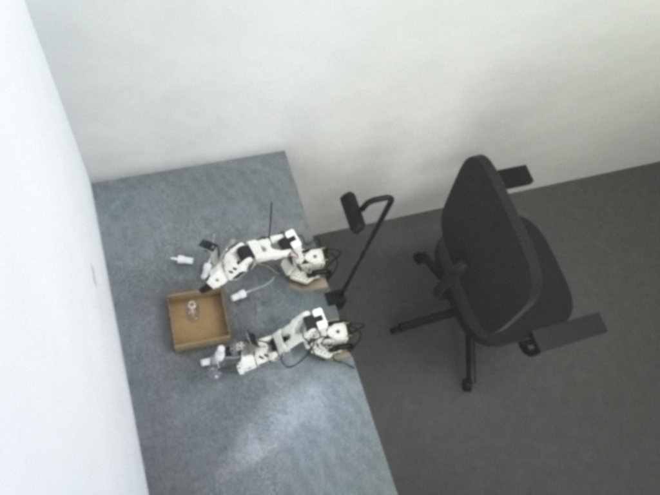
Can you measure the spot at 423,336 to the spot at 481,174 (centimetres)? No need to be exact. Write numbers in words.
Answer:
one hundred nine centimetres
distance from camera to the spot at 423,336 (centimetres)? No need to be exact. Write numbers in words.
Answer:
two hundred sixty-one centimetres
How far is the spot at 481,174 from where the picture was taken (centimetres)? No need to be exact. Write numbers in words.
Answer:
one hundred sixty-eight centimetres
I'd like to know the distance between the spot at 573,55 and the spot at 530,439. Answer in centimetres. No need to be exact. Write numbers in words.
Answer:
one hundred fifty-one centimetres
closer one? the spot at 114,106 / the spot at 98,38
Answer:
the spot at 98,38
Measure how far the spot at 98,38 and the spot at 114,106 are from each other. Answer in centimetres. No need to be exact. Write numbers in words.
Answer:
twenty-four centimetres
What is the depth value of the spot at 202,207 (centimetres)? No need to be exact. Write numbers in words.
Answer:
one hundred eighty-six centimetres
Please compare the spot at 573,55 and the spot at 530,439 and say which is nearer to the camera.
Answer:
the spot at 573,55
